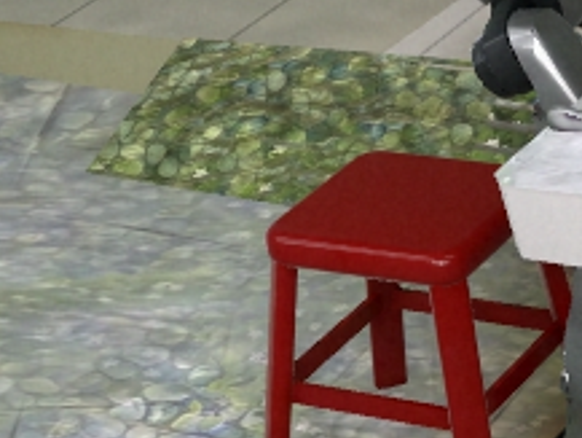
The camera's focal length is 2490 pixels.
The distance from the camera to the red stool at (387, 243) is 3.17 m.
The point at (470, 232) sits 3.17 m from the camera.
From the viewpoint of this photo, the point at (470, 213) is 3.22 m away.
